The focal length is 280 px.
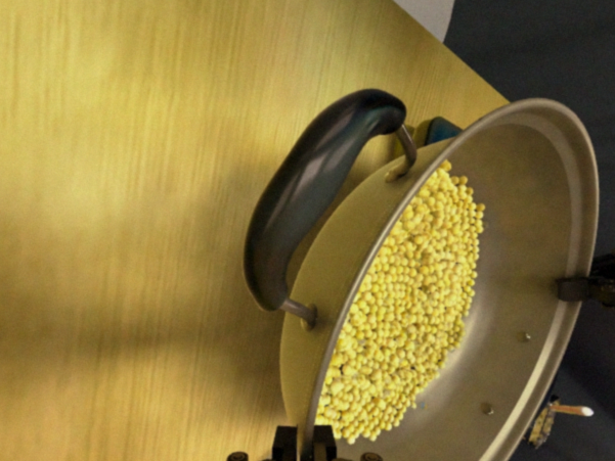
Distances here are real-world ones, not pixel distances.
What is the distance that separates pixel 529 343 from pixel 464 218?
13.3 centimetres

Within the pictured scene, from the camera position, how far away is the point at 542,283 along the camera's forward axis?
25.5cm

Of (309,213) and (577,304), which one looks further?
(577,304)

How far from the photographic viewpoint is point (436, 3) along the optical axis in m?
1.358

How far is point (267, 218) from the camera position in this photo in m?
0.078

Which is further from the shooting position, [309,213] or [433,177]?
[433,177]

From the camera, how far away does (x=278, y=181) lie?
78 millimetres

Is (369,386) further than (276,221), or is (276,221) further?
(369,386)

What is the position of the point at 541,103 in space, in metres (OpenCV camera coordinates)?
(0.107, -0.058, 0.134)

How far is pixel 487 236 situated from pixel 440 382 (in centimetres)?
14.8

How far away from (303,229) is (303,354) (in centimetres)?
6.4

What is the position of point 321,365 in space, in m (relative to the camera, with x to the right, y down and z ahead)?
(0.005, 0.044, 0.091)

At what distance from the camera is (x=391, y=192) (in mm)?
120

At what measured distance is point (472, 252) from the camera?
0.275 meters

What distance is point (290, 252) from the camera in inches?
3.30

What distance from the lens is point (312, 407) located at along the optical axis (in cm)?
9.2

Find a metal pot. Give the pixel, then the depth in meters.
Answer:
(545, 155), 0.189 meters

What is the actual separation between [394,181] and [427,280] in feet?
0.436
